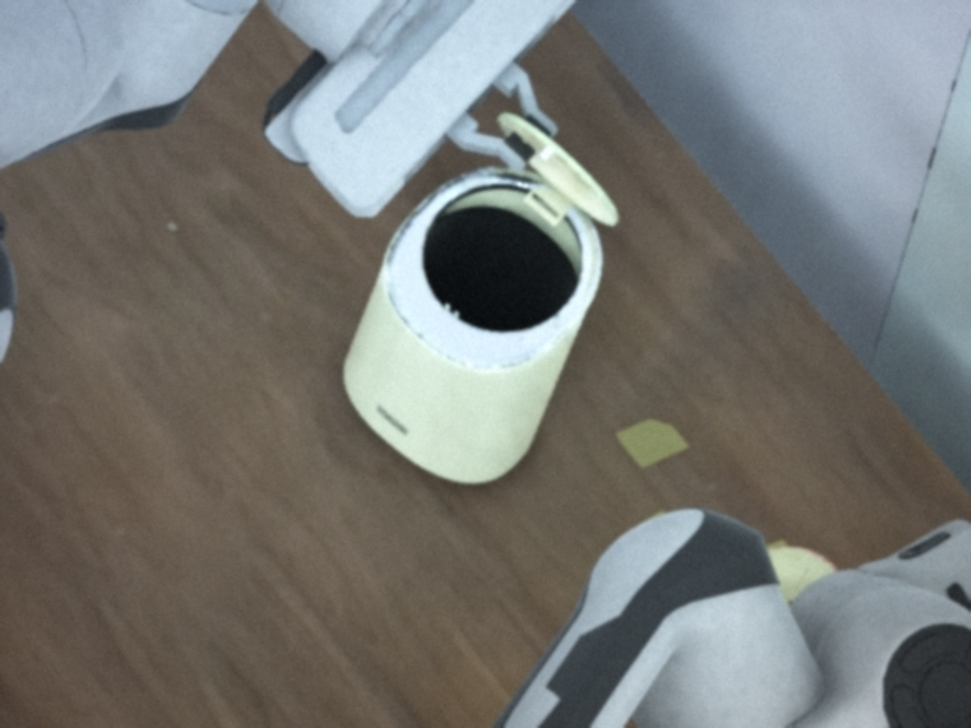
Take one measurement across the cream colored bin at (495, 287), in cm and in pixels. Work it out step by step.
Actual size ≈ 12.3 cm
Edges: (385, 256), (574, 337)
Size in the image = √((574 - 385)² + (337 - 256)²) = 206 px
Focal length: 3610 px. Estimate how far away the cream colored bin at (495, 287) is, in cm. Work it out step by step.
Distance from the camera = focal length · actual size / size in the image = 3610 · 12.3 / 206 = 215.5 cm
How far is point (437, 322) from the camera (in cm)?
213.6
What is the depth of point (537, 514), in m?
2.270
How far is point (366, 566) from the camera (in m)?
2.262
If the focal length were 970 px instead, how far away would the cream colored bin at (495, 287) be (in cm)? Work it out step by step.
Distance from the camera = focal length · actual size / size in the image = 970 · 12.3 / 206 = 57.9 cm
